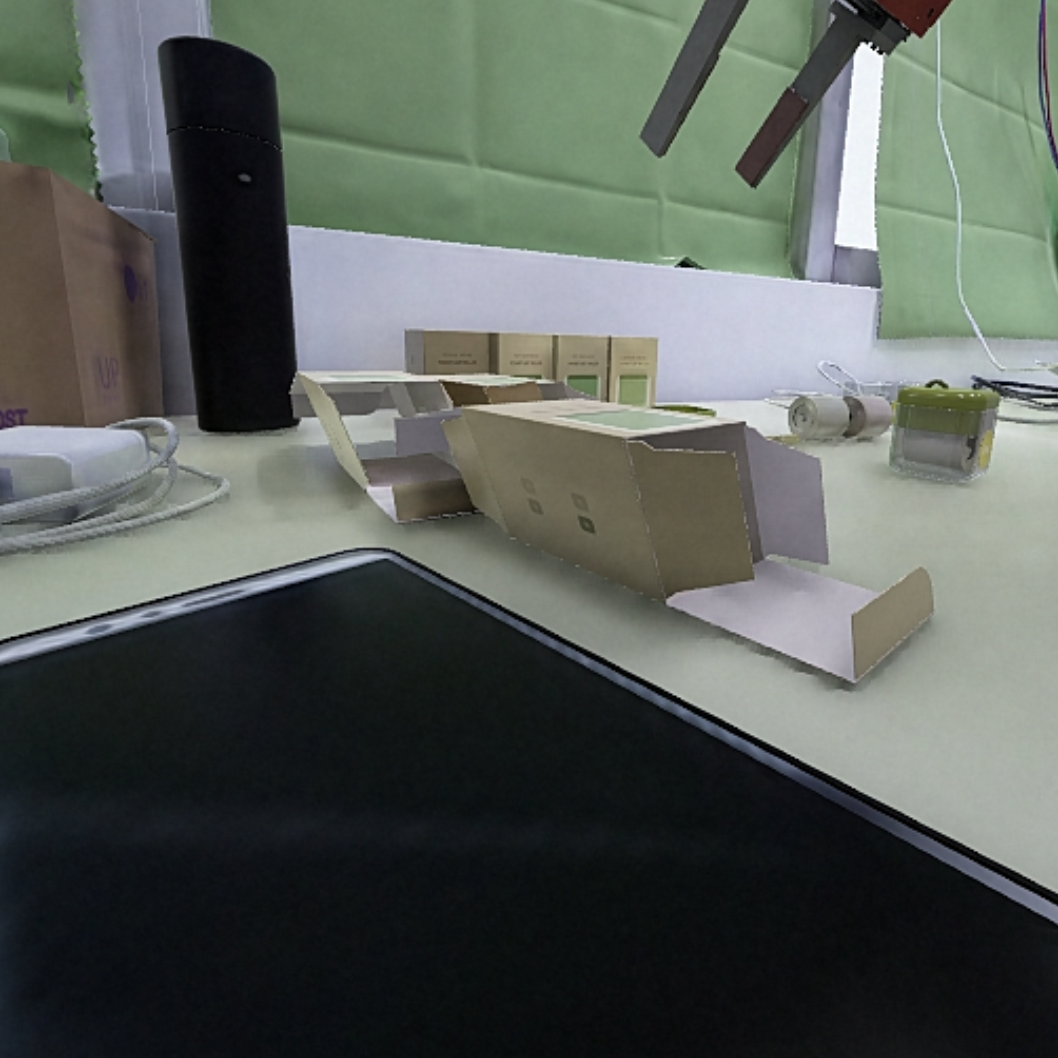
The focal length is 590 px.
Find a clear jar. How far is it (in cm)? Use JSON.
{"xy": [941, 454], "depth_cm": 30.0}
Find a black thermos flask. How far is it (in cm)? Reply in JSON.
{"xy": [226, 277], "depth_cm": 34.5}
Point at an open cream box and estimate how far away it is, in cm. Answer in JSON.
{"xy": [435, 475], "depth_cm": 27.7}
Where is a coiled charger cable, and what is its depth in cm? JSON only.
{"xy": [22, 508], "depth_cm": 17.4}
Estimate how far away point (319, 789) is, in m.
0.070
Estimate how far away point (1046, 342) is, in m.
0.960
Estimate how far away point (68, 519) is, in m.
0.198
